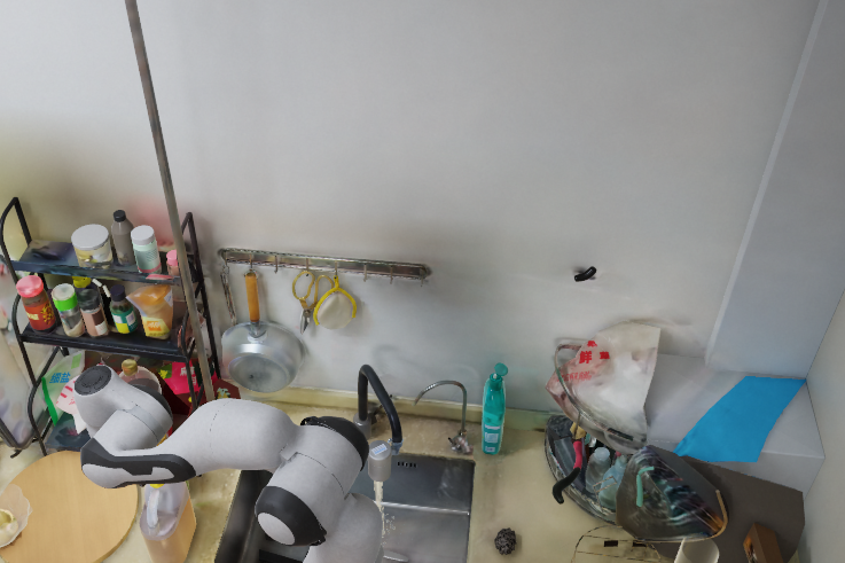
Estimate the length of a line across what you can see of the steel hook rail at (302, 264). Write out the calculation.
True span ~ 45.9 cm
Opposite edges: (222, 258), (426, 275)
Span in pixels = sqrt((426 - 222)**2 + (275 - 258)**2) = 205 px
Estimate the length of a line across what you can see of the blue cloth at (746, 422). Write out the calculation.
True span ~ 12.3 cm
Opposite edges: (720, 399), (765, 439)
Span in pixels = sqrt((765 - 720)**2 + (439 - 399)**2) = 60 px
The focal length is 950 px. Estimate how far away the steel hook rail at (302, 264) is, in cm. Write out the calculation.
Depth = focal length * true span / span in pixels = 950 * 45.9 / 205 = 212.7 cm
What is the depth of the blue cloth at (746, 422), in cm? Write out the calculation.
Depth = focal length * true span / span in pixels = 950 * 12.3 / 60 = 194.8 cm
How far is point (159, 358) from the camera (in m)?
2.098
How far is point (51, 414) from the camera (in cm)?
233.1
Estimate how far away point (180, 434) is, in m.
1.532
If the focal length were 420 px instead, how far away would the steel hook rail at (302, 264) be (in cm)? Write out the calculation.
Depth = focal length * true span / span in pixels = 420 * 45.9 / 205 = 94.0 cm
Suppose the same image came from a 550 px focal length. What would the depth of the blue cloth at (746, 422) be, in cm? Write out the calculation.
Depth = focal length * true span / span in pixels = 550 * 12.3 / 60 = 112.8 cm
